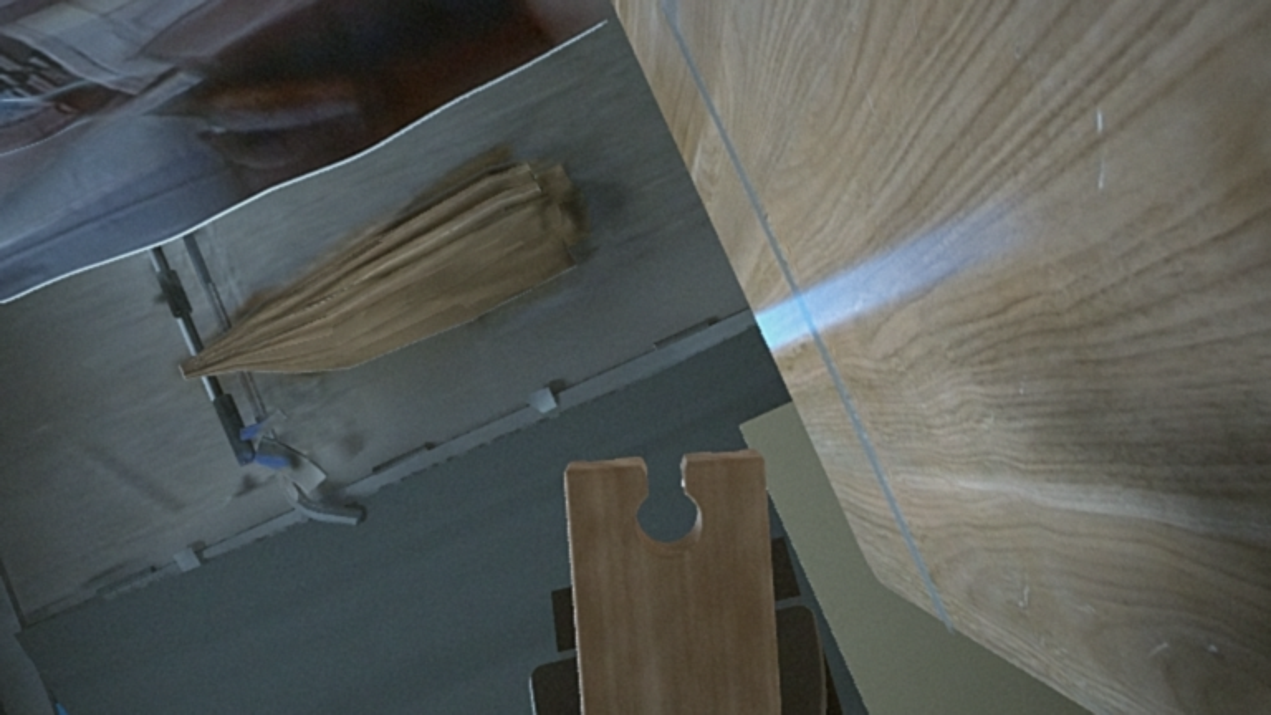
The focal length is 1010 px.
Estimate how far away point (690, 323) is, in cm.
212.5
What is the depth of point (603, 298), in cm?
213.0
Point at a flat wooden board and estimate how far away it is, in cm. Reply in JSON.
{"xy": [629, 596], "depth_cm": 19.5}
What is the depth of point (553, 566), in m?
2.036
